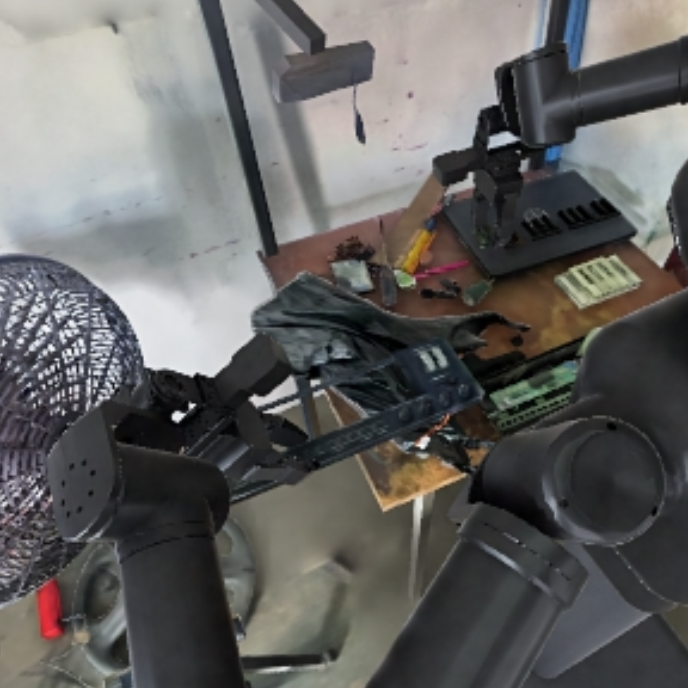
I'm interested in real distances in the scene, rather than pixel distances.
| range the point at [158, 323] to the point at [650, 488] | 1.218 m |
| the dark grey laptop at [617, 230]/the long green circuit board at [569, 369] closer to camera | the long green circuit board |
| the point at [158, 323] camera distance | 1.365 m |
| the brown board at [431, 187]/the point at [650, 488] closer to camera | the point at [650, 488] |
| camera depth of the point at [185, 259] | 1.272 m |
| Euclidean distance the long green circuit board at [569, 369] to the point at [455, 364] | 0.245 m |
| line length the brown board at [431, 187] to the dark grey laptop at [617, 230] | 0.416 m |
